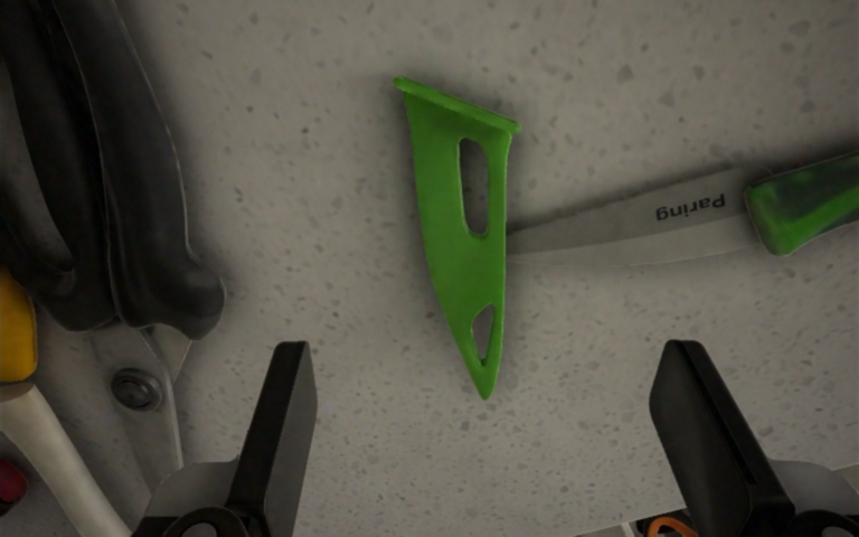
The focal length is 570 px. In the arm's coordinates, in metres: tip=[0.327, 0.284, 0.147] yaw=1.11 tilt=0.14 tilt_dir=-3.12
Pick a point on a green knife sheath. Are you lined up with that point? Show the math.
Green knife sheath: at (449, 257)
Going straight down, the gripper lands at: (479, 249)
Offset right in the image: about -0.009 m
Offset up in the image: about -0.004 m
Image right, in the arm's axes = (cos(yaw), sin(yaw)) = (cos(1.11), sin(1.11)) = (0.445, 0.896)
Image up, in the arm's axes = (-sin(yaw), cos(yaw)) = (-0.896, 0.445)
Move = offset right * image right + offset up * image up = -0.009 * (0.445, 0.896) + (-0.004) * (-0.896, 0.445) = (0.000, -0.010) m
New position = tip + move = (0.327, 0.284) + (0.000, -0.010) = (0.327, 0.274) m
Distance to move = sqrt(0.000^2 + (-0.010)^2) = 0.010 m
Lined up (within 0.02 m)? 0.010 < 0.02, so yes
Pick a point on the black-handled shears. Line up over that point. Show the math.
Black-handled shears: at (96, 119)
Going straight down, the gripper lands at: (479, 249)
Offset right in the image: about -0.106 m
Offset up in the image: about 0.039 m
Image right, in the arm's axes = (cos(yaw), sin(yaw)) = (cos(1.11), sin(1.11)) = (0.445, 0.896)
Image up, in the arm's axes = (-sin(yaw), cos(yaw)) = (-0.896, 0.445)
Move = offset right * image right + offset up * image up = -0.106 * (0.445, 0.896) + 0.039 * (-0.896, 0.445) = (-0.082, -0.078) m
New position = tip + move = (0.327, 0.284) + (-0.082, -0.078) = (0.245, 0.206) m
Distance to move = sqrt((-0.082)^2 + (-0.078)^2) = 0.113 m
Lined up already (within 0.02 m)? 0.113 >= 0.02, so no
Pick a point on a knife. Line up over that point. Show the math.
Knife: at (687, 220)
Going straight down, the gripper lands at: (479, 249)
Offset right in the image: about 0.062 m
Offset up in the image: about 0.008 m
Image right, in the arm's axes = (cos(yaw), sin(yaw)) = (cos(1.11), sin(1.11)) = (0.445, 0.896)
Image up, in the arm's axes = (-sin(yaw), cos(yaw)) = (-0.896, 0.445)
Move = offset right * image right + offset up * image up = 0.062 * (0.445, 0.896) + 0.008 * (-0.896, 0.445) = (0.020, 0.059) m
New position = tip + move = (0.327, 0.284) + (0.020, 0.059) = (0.347, 0.343) m
Distance to move = sqrt(0.020^2 + 0.059^2) = 0.062 m
Lined up already (within 0.02 m)? 0.062 >= 0.02, so no
